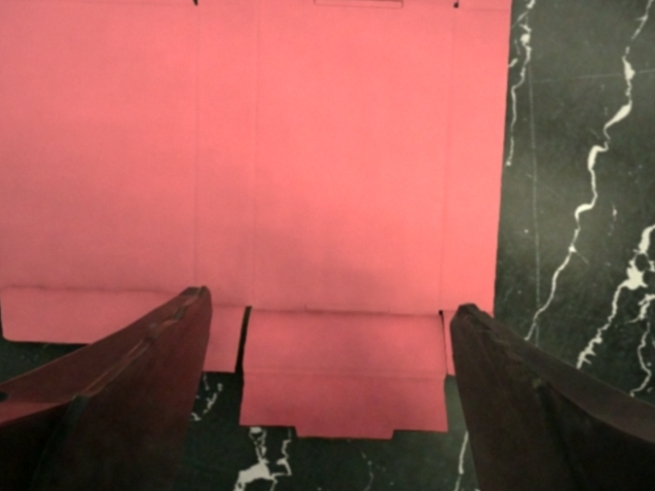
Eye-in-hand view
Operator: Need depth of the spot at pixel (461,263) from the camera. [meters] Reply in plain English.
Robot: The spot at pixel (461,263) sits 0.21 meters from the camera.
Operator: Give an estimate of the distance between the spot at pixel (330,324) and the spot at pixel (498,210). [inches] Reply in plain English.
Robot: The direct distance between the spot at pixel (330,324) and the spot at pixel (498,210) works out to 3 inches.
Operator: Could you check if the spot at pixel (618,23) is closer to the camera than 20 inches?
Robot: Yes.
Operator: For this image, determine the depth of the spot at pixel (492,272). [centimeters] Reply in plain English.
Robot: The spot at pixel (492,272) is at a depth of 21 centimeters.
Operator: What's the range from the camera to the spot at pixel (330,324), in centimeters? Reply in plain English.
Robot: Measured from the camera, the spot at pixel (330,324) is 21 centimeters away.
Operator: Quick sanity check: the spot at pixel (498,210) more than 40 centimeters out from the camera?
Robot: No.
